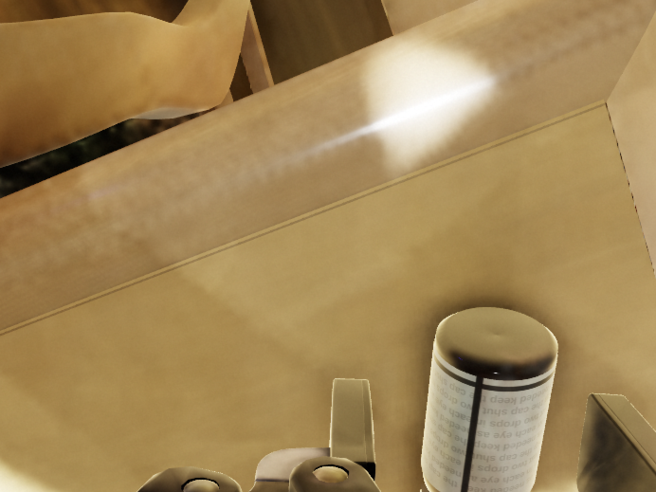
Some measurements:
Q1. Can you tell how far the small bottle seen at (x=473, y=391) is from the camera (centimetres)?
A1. 16.2 cm

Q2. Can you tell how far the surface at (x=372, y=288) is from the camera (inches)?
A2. 7.1 in

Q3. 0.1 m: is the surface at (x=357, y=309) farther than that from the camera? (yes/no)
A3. Yes

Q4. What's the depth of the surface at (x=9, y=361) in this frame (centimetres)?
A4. 19.0 cm

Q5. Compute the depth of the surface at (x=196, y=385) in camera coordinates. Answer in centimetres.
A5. 19.1 cm

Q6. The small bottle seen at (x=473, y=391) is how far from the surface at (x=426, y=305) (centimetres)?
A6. 2.6 cm

